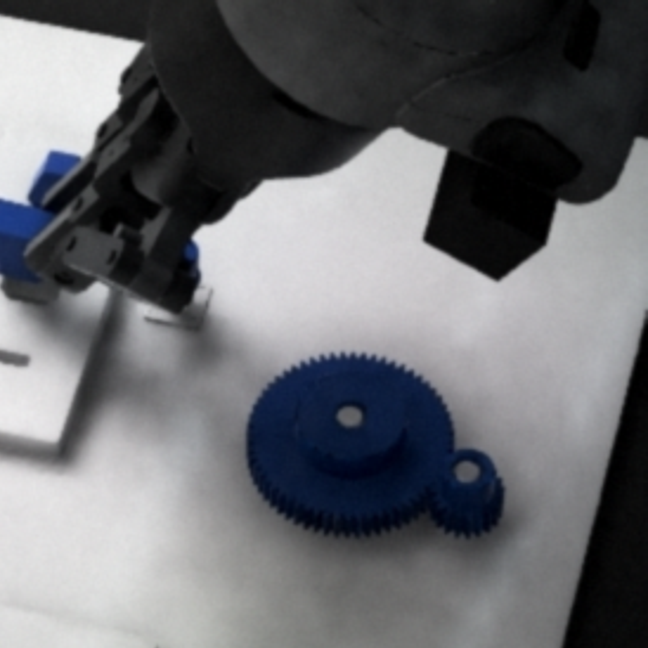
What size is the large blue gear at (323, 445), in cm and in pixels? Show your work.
Real span: about 6.2 cm
Edge pixels: (245, 445), (453, 445)
Apparent span = 453 - 245 = 208 px
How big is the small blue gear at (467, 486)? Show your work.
Real span: about 2.7 cm
Edge pixels: (467, 449), (467, 538)
Apparent span = 538 - 449 = 89 px
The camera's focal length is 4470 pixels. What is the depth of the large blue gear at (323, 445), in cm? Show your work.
Distance from the camera = focal length * real span / apparent span = 4470 * 6.2 / 208 = 133.2 cm
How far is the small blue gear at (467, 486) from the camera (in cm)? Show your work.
Distance from the camera = focal length * real span / apparent span = 4470 * 2.7 / 89 = 135.6 cm
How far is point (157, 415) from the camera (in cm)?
136.6
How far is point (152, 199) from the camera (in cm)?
127.7
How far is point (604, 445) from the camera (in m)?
1.350
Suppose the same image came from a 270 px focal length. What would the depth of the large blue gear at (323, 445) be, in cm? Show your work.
Distance from the camera = focal length * real span / apparent span = 270 * 6.2 / 208 = 8.0 cm
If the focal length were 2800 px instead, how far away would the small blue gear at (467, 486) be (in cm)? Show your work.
Distance from the camera = focal length * real span / apparent span = 2800 * 2.7 / 89 = 84.9 cm
